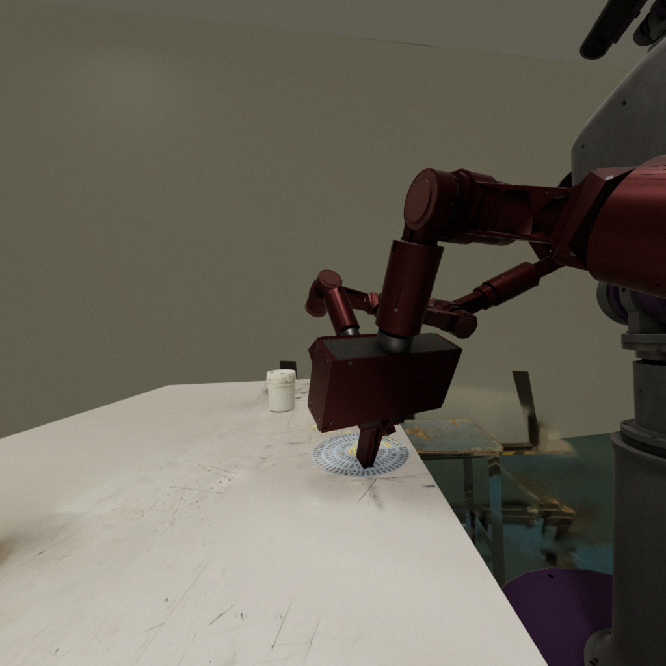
Measured point to point, the white jar near (285, 392) and the pale blue round disc near (389, 456) are 30.6 centimeters apart.
Measured point to point, point (366, 342) and point (636, 411) are 48.7 centimeters apart.
Measured point to point, the worn furniture near (428, 439) and point (394, 391) are 80.3 centimeters apart.
Measured point to point, point (499, 465) and point (637, 371) are 61.1 centimeters apart.
Measured point to point, point (550, 192) and point (315, 456) are 37.7 centimeters apart.
